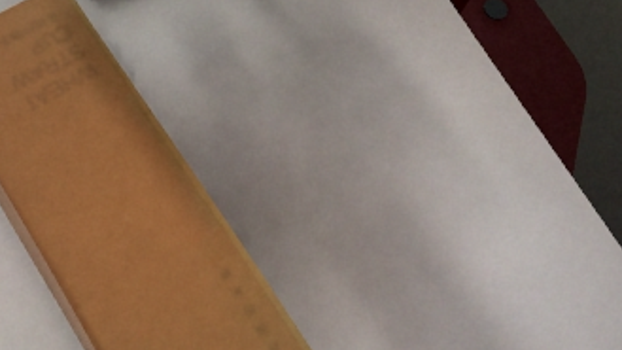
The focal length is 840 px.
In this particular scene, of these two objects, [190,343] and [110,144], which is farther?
[110,144]

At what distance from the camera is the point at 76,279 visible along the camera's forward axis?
0.304 metres

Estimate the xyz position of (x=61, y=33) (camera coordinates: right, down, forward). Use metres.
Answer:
(-0.103, -0.059, 0.341)

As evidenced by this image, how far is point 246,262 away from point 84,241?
6.2cm

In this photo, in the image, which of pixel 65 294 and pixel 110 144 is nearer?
pixel 65 294

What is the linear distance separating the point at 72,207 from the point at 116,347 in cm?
5.6

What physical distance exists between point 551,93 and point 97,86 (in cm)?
72.3

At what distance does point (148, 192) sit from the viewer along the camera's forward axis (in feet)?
1.055

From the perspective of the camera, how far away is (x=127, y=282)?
0.307m

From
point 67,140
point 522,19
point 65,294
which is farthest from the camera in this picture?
point 522,19

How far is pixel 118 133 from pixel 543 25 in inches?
30.29

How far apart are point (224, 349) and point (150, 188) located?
6.8 cm

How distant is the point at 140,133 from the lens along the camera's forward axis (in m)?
0.330

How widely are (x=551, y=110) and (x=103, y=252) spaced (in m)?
0.737

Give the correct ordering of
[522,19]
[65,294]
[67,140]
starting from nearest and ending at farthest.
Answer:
[65,294]
[67,140]
[522,19]

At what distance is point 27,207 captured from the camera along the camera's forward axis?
0.310 m

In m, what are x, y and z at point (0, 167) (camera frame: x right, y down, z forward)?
(-0.119, -0.003, 0.314)

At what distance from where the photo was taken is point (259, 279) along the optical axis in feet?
1.040

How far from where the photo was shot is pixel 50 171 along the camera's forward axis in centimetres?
31.7

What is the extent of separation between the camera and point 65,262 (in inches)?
12.01

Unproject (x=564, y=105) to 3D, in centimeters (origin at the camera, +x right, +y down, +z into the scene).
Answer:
(28.0, -7.8, 96.1)

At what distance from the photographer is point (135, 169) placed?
32.4cm

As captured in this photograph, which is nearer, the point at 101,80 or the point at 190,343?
the point at 190,343
